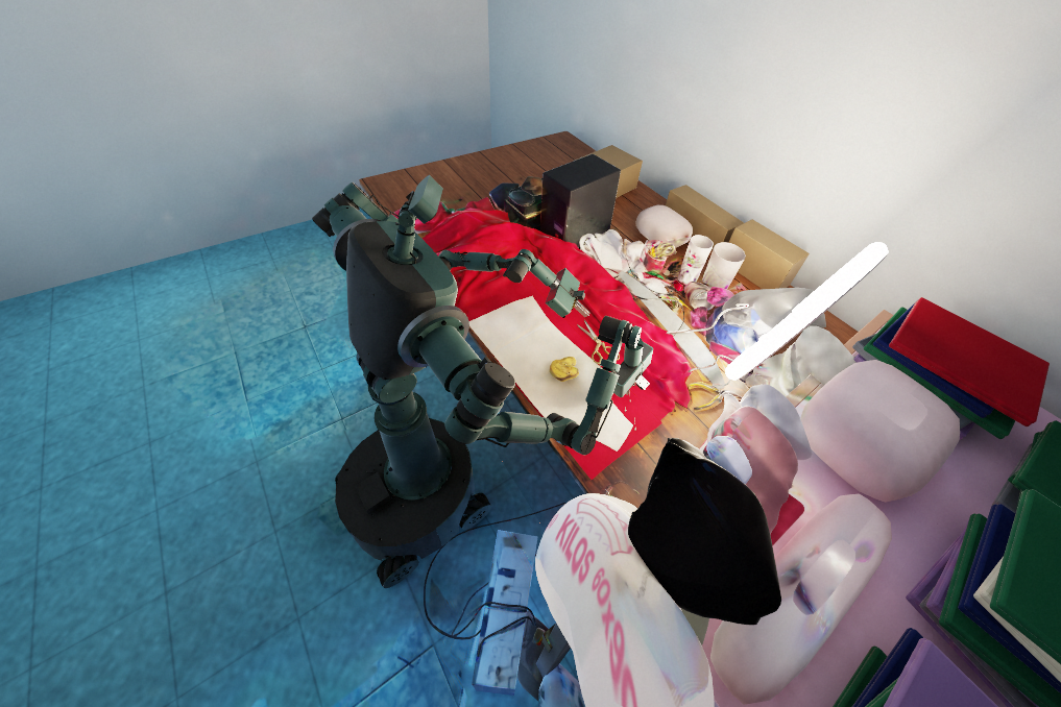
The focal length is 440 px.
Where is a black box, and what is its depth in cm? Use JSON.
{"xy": [561, 206], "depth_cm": 164.6}
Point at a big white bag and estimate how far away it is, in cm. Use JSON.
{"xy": [659, 703], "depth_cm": 61.0}
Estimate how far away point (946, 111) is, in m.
1.237
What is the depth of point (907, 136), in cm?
133.1
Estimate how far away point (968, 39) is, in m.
1.151
